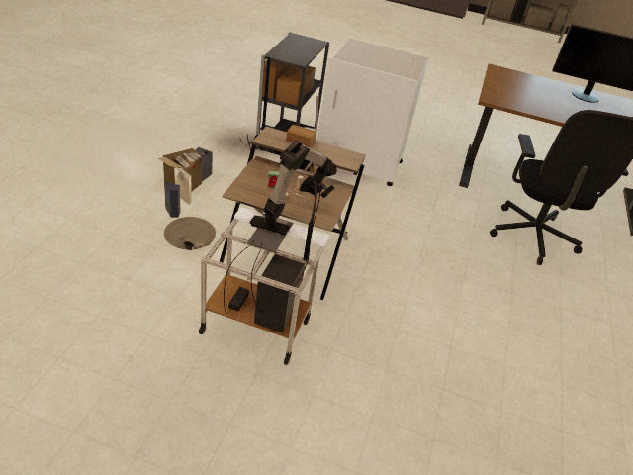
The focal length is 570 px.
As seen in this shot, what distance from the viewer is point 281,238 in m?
2.889

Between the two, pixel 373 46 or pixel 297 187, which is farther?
pixel 373 46

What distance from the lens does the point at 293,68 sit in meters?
4.308

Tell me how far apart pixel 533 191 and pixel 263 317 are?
1.955 m

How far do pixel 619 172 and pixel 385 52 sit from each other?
1747mm

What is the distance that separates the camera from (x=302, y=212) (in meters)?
3.071

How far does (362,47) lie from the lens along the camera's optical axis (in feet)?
13.533

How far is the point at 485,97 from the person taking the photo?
4047mm

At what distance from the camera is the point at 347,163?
128.19 inches

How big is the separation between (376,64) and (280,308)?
6.495ft

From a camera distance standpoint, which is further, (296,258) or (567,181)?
(567,181)

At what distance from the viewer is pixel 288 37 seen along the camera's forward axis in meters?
4.352

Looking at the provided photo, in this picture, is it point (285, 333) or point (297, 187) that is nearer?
point (285, 333)

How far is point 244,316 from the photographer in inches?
115.93

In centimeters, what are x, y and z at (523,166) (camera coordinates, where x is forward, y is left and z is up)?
(387.2, -139.8, 47.7)

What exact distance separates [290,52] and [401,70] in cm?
82.2

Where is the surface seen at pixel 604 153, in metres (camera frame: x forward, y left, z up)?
(3.338, -1.677, 0.486)
